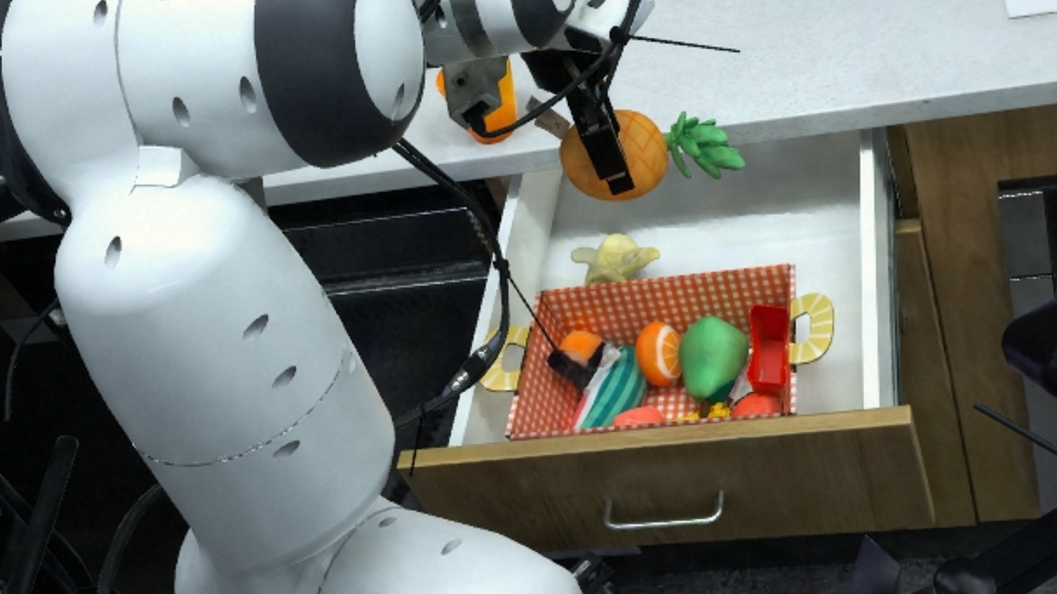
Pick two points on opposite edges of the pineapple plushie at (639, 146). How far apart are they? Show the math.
Real size ~ 7.4 cm
Edge pixels: (638, 196), (640, 113)
Size in pixels = sqrt((640 - 638)**2 + (196 - 113)**2) = 83 px
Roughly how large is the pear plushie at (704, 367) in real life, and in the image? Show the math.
Real size ~ 7.7 cm
Edge pixels: (690, 397), (727, 323)
Size in pixels = sqrt((727 - 690)**2 + (397 - 323)**2) = 83 px
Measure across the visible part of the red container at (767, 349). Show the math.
Real size ~ 8.0 cm
Edge pixels: (765, 393), (770, 306)
Size in pixels = sqrt((770 - 765)**2 + (393 - 306)**2) = 87 px
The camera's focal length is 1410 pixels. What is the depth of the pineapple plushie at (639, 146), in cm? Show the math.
Distance = focal length * real size / size in pixels = 1410 * 7.4 / 83 = 125.7 cm
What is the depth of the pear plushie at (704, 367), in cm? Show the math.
Distance = focal length * real size / size in pixels = 1410 * 7.7 / 83 = 130.8 cm
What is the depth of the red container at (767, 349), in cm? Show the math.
Distance = focal length * real size / size in pixels = 1410 * 8.0 / 87 = 129.7 cm
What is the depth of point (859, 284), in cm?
142.4
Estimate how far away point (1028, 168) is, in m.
1.43
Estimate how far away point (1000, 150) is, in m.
1.42
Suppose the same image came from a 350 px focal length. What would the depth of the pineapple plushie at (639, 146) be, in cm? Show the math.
Distance = focal length * real size / size in pixels = 350 * 7.4 / 83 = 31.2 cm
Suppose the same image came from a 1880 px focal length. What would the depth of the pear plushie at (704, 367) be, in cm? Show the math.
Distance = focal length * real size / size in pixels = 1880 * 7.7 / 83 = 174.4 cm
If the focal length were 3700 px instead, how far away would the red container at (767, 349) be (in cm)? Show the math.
Distance = focal length * real size / size in pixels = 3700 * 8.0 / 87 = 340.2 cm
